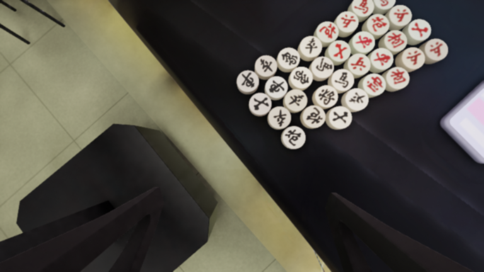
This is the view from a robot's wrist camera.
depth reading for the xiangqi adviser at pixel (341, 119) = 201 millimeters
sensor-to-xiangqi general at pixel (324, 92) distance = 203 millimeters
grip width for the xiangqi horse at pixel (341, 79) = 26 millimeters
